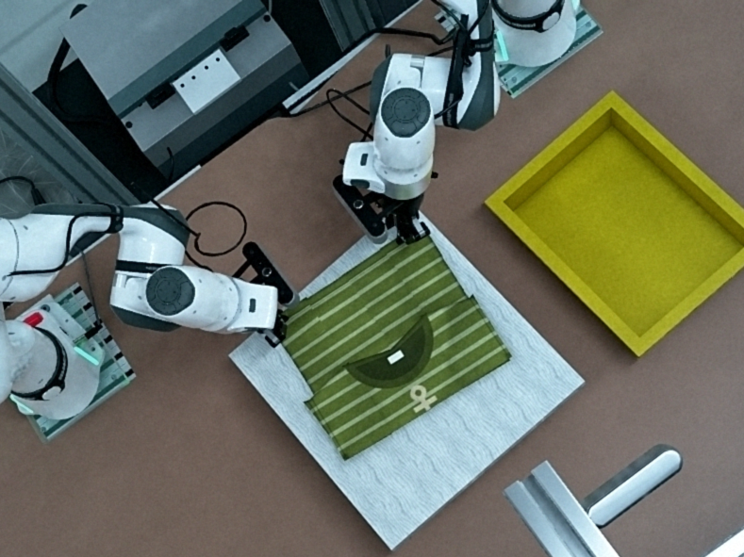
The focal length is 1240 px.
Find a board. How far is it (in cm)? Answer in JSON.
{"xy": [524, 392], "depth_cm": 194.0}
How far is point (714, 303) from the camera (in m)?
2.005
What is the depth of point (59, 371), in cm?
210.0
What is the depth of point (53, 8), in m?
3.403
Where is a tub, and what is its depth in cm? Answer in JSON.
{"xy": [627, 212], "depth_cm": 207.5}
